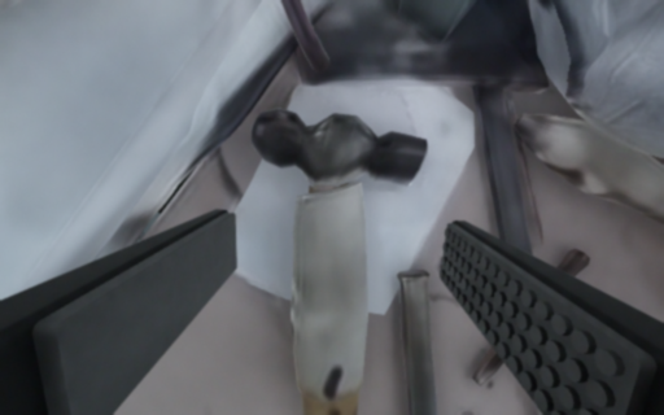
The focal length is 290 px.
**How would you describe where the curved dark brown rod at column 298, row 16 is, relative to the fingers, on all three gripper axes?**
1.7 centimetres left / 8.6 centimetres up / 2.7 centimetres forward

**How would you describe where the ball peen hammer at column 339, row 154 is, relative to the fingers, on all three gripper axes?**
0.0 centimetres right / 3.0 centimetres up / 3.1 centimetres forward

**How would you describe where the spot at pixel column 654, row 114 is, relative to the fingers, on all three gripper axes?**
13.6 centimetres right / 4.7 centimetres up / 2.9 centimetres forward

**How would you describe where the spot at pixel column 427, row 328 is, relative to the fingers, on all three gripper axes?**
4.8 centimetres right / 6.2 centimetres down / 3.4 centimetres forward

**How would you describe where the spot at pixel column 606, row 59 is, relative to the fingers, on all three gripper axes?**
12.2 centimetres right / 7.3 centimetres up / 4.2 centimetres forward

